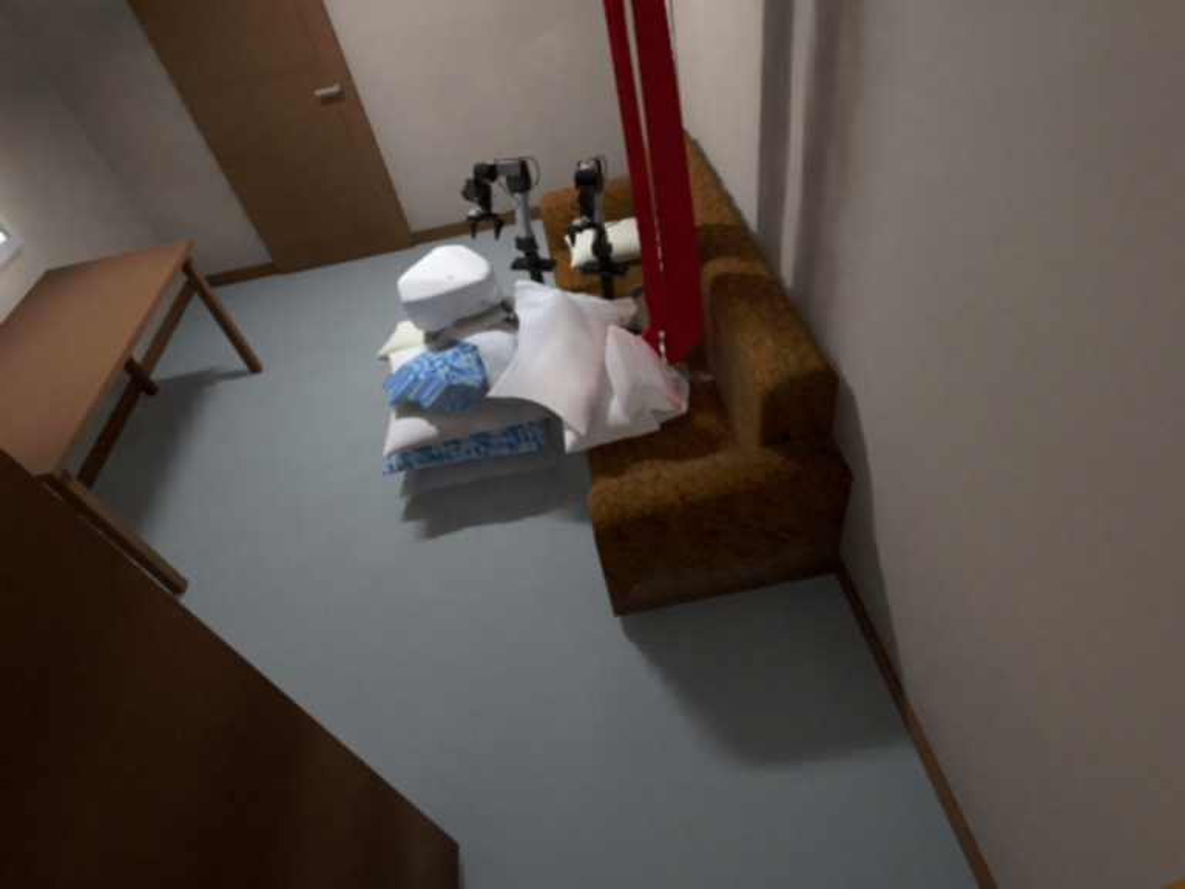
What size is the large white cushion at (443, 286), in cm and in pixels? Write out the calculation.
Real size ≈ 37.9 cm
Edge pixels: (402, 303), (491, 267)
Apparent size = √((491 − 402)² + (303 − 267)²) = 96 px
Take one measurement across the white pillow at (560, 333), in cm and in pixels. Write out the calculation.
Real size ≈ 43.2 cm
Edge pixels: (533, 401), (577, 293)
Apparent size = √((577 − 533)² + (401 − 293)²) = 117 px
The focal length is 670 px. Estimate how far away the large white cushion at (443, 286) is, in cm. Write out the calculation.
Distance from the camera = focal length × real size ÷ apparent size = 670 × 37.9 ÷ 96 = 264.5 cm
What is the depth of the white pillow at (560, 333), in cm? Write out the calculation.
Distance from the camera = focal length × real size ÷ apparent size = 670 × 43.2 ÷ 117 = 247.4 cm
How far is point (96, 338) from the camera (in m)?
2.629
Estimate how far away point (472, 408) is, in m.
2.573
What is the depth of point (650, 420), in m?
2.333
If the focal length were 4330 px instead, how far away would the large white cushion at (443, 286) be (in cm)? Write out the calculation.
Distance from the camera = focal length × real size ÷ apparent size = 4330 × 37.9 ÷ 96 = 1709.4 cm
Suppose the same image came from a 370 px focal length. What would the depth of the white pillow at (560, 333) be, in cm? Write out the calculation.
Distance from the camera = focal length × real size ÷ apparent size = 370 × 43.2 ÷ 117 = 136.6 cm
